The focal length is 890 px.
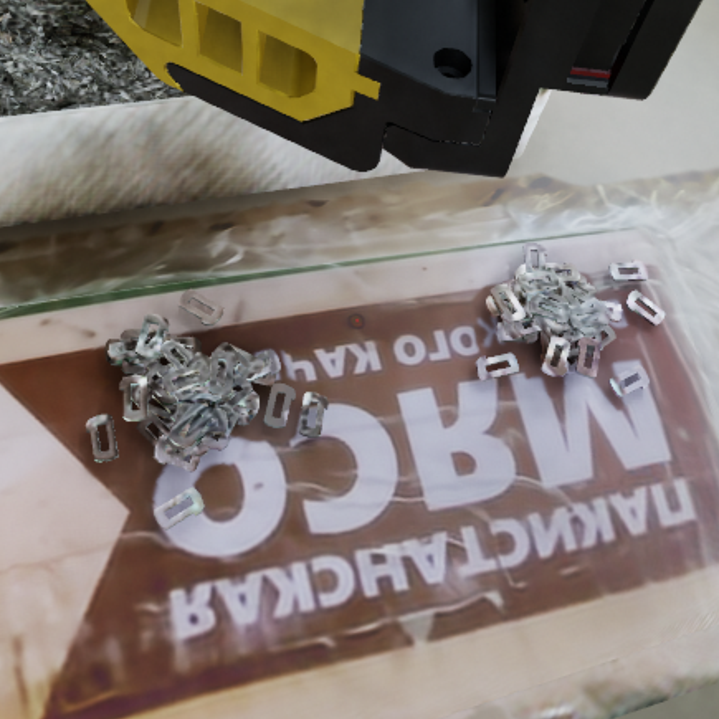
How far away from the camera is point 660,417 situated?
0.842 ft

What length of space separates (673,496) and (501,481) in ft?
0.17

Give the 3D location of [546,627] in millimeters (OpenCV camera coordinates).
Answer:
(49, 70, 230)

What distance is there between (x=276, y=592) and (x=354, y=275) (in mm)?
92

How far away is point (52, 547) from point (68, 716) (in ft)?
0.13

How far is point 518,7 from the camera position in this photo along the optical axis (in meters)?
0.12

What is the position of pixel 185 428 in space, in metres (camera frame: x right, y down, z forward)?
(-0.044, 0.018, 0.225)

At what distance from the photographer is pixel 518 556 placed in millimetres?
233

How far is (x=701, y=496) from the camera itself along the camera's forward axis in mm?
250

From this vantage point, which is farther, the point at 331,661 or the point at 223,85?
the point at 331,661

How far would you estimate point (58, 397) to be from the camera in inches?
9.00

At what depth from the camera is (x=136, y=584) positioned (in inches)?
8.43

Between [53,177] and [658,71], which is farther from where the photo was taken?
[53,177]

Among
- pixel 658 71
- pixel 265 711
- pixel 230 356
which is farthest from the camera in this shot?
pixel 230 356

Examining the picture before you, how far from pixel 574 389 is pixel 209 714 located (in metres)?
0.13

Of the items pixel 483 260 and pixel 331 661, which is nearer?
pixel 331 661

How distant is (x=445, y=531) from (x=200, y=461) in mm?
66

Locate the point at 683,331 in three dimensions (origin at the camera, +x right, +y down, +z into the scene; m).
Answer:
(0.098, -0.008, 0.271)

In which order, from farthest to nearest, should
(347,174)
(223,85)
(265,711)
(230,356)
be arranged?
1. (347,174)
2. (230,356)
3. (265,711)
4. (223,85)

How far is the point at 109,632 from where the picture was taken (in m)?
0.21

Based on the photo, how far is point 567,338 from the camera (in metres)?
0.26

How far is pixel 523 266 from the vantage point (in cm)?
26.0

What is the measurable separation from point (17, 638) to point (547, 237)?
0.18 m
